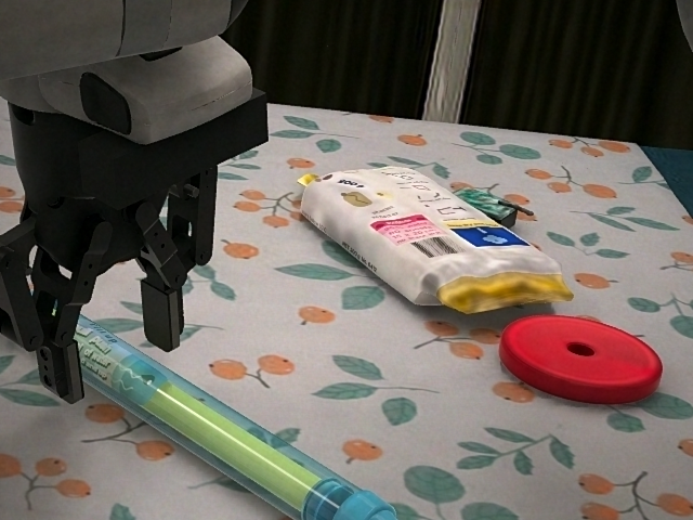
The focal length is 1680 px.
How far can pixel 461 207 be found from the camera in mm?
1145

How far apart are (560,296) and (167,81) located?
0.405 meters

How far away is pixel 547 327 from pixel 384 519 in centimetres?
29.3

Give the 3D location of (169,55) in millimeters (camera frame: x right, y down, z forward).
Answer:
(-78, -90, 740)

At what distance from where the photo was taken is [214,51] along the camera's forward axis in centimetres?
74.9

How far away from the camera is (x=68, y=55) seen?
647 millimetres

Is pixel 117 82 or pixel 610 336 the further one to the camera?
pixel 610 336

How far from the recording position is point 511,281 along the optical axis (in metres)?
1.051

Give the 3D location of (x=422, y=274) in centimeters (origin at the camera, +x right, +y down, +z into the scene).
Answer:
(4.8, 0.9, 104.4)

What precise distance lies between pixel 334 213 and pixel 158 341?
261mm

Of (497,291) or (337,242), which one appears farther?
(337,242)

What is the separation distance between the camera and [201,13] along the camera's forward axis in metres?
0.655

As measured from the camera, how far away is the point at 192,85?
72.9 centimetres

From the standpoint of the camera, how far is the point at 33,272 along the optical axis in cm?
83.6

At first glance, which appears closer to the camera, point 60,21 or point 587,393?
point 60,21

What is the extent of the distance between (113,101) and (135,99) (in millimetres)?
14

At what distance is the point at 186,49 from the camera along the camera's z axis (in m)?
0.746
